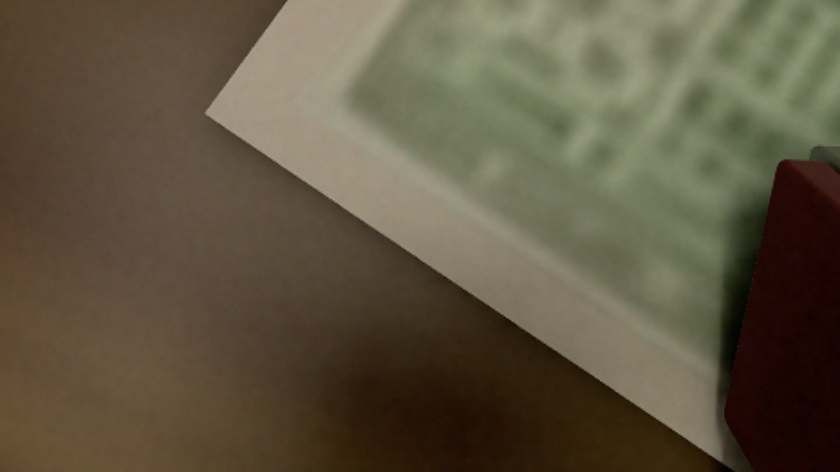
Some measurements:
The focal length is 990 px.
[request] Are you pointing at the spot at pixel column 170, row 120 closely enough that the miss is under 1 inch? Answer yes or no.
[reply] Yes
[request] Is the robot's tool lined up with the spot at pixel column 107, row 196, allowing 0.3 inches of error? Answer yes or no.
[reply] No
